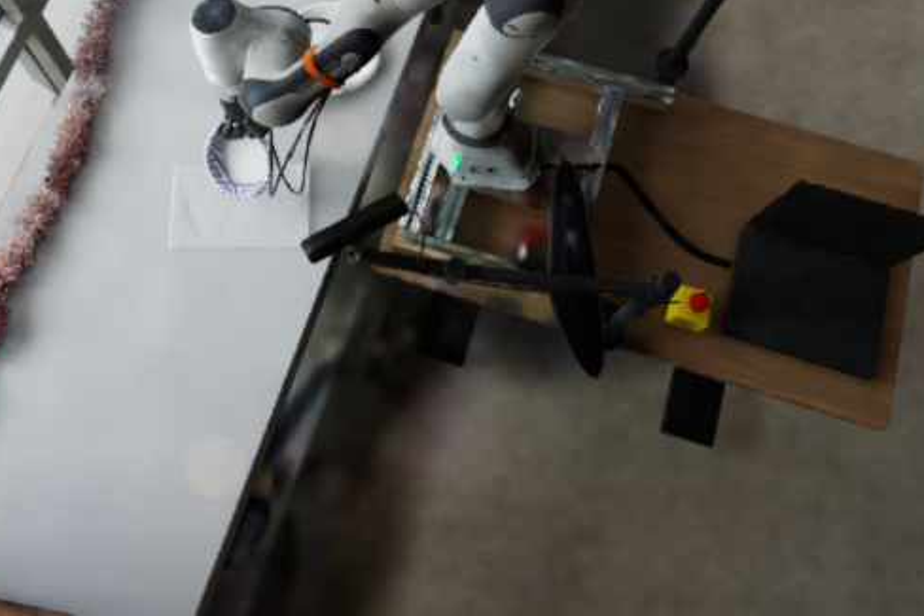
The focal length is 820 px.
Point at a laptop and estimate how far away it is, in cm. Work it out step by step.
Pixel: (830, 290)
Edge pixels: (811, 363), (863, 197)
Span in pixels = √((863 - 811)² + (363 - 197)²) = 174 px
True span ≈ 34.1 cm
Depth = focal length × true span / span in pixels = 820 × 34.1 / 174 = 160.7 cm
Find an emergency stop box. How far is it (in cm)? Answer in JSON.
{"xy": [690, 306], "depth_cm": 157.7}
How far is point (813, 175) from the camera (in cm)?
174.2
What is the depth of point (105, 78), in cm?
172.6
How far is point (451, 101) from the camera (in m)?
1.323
